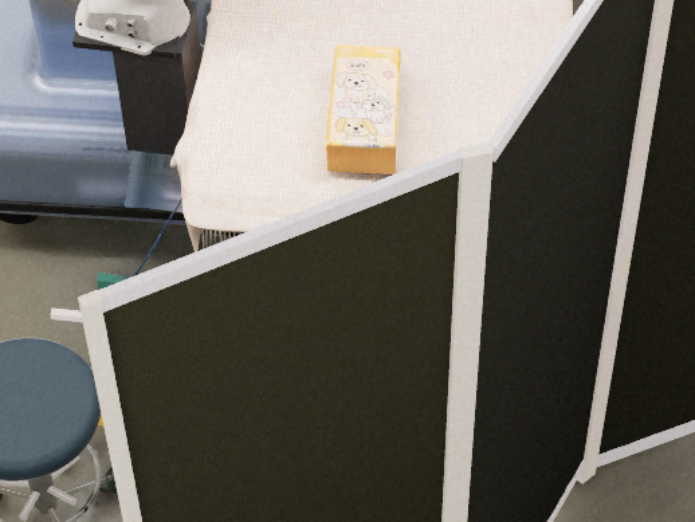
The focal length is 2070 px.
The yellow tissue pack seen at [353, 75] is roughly 0.13 m across.
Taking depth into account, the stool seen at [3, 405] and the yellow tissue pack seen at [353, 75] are 0.90 m apart.
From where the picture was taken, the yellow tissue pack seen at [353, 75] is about 3.92 m away.
